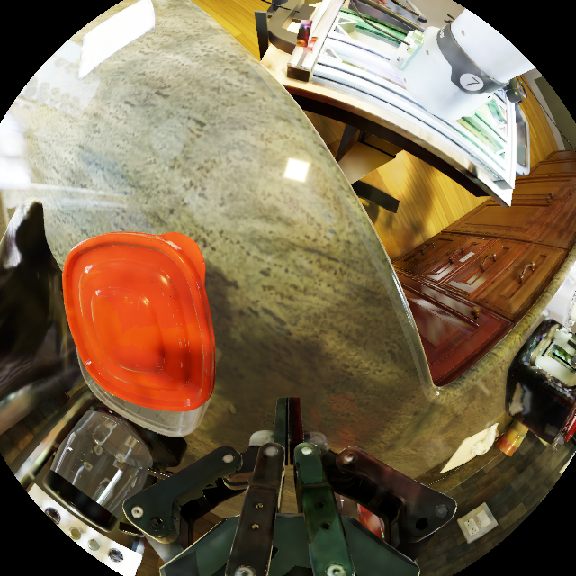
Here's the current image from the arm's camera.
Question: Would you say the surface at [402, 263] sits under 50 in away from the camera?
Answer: Yep.

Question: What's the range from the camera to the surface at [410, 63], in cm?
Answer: 19.3

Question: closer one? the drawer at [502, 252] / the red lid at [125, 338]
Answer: red lid

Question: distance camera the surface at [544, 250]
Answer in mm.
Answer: 372

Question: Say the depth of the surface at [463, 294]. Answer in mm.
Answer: 521

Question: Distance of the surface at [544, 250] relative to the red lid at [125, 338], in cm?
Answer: 95.4

